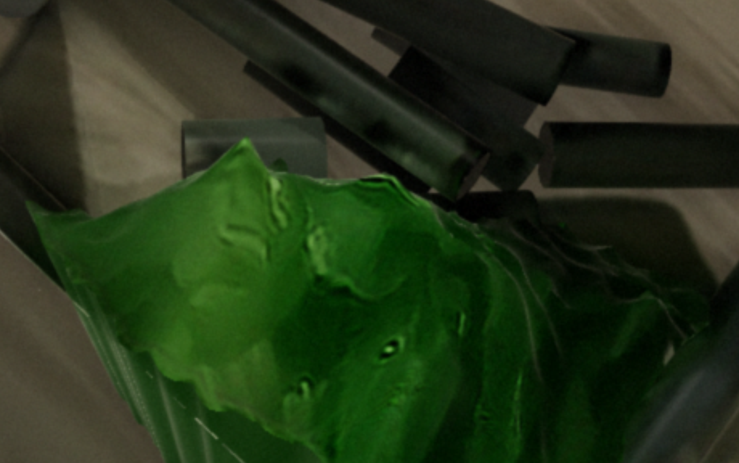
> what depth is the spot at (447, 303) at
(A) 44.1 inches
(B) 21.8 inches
(B)
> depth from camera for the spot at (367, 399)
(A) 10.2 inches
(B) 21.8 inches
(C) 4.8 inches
(B)
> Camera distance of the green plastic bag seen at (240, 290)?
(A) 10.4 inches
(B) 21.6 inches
(B)
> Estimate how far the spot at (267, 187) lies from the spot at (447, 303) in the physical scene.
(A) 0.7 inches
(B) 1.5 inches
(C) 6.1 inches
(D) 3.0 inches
(D)
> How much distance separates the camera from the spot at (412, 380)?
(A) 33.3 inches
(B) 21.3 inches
(B)
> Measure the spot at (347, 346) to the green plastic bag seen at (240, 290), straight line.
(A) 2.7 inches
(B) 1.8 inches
(B)
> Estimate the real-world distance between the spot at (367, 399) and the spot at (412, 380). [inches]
0.8 inches
